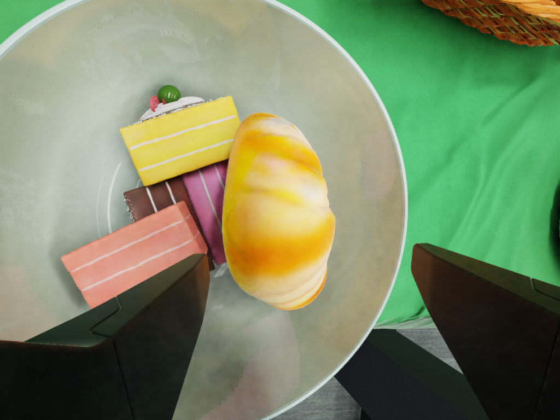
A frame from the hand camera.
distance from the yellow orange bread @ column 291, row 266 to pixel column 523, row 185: 0.327 meters
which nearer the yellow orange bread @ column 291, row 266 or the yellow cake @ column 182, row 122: the yellow orange bread
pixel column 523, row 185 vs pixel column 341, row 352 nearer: pixel column 341, row 352
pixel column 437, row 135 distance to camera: 0.304 meters
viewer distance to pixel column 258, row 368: 0.188 meters
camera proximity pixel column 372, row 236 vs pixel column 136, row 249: pixel column 136, row 249
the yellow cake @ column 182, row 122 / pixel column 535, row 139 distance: 0.362 meters
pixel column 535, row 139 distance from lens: 0.348 meters
